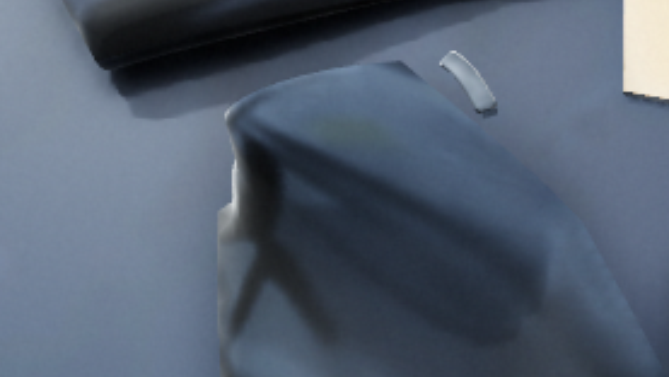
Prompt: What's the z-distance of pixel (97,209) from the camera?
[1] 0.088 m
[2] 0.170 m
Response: 2

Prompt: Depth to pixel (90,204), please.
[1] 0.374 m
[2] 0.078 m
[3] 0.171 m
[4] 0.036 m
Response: 3

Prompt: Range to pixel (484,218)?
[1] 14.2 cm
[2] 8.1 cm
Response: 1

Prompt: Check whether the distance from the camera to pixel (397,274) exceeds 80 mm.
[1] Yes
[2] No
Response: 1

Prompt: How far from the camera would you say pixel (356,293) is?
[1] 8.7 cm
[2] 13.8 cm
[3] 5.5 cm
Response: 2

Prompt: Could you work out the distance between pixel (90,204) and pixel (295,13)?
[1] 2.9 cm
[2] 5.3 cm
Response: 2

